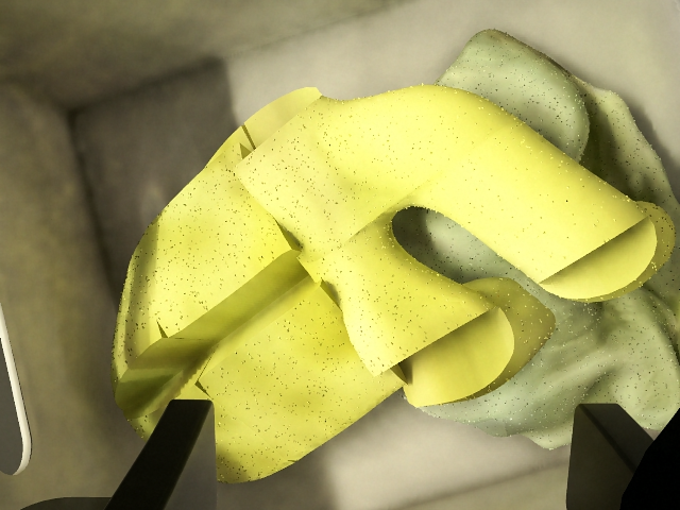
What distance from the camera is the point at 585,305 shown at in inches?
11.98

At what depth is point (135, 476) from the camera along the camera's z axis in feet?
0.279

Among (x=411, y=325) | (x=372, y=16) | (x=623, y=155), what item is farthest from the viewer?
(x=372, y=16)

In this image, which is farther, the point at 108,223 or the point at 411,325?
the point at 108,223

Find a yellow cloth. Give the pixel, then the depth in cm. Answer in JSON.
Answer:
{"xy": [252, 276], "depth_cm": 27.4}

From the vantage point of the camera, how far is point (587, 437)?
10.5 centimetres

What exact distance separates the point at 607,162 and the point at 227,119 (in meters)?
0.206

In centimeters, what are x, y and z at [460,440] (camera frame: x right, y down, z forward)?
(6.4, 9.8, 34.9)

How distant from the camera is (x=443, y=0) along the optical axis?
1.225 feet

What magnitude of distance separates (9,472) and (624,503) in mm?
422

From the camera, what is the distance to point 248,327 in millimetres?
300

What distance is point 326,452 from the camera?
35.4cm

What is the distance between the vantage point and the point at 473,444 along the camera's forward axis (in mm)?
348

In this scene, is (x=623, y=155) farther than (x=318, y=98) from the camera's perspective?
Yes

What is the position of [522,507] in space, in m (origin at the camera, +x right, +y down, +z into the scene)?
(0.083, 0.116, 0.303)

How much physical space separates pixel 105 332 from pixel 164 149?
108 millimetres

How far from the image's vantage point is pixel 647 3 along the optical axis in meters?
0.363

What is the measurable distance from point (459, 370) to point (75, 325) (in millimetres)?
185
